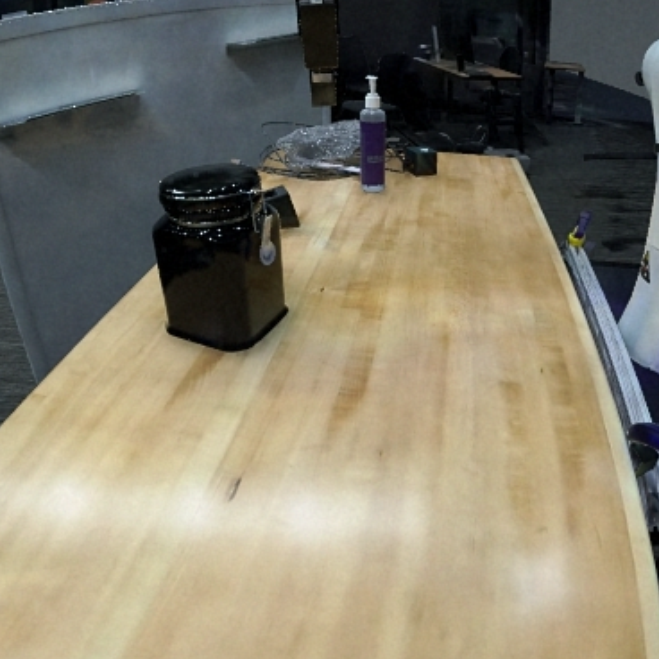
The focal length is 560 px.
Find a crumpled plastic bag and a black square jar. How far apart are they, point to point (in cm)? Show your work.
Crumpled plastic bag: at (303, 142), depth ≈ 113.6 cm
Black square jar: at (215, 230), depth ≈ 54.7 cm
Difference across the image ≈ 29.9 cm
Depth difference = 113.6 − 54.7 = 58.9 cm
Straight-line distance = √(difference across the image² + depth difference²) = √(29.9² + 58.9²) = 66.1 cm
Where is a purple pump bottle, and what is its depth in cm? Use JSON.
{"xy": [368, 131], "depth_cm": 96.2}
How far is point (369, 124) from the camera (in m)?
0.95
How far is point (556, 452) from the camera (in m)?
0.42
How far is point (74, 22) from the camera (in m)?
1.09
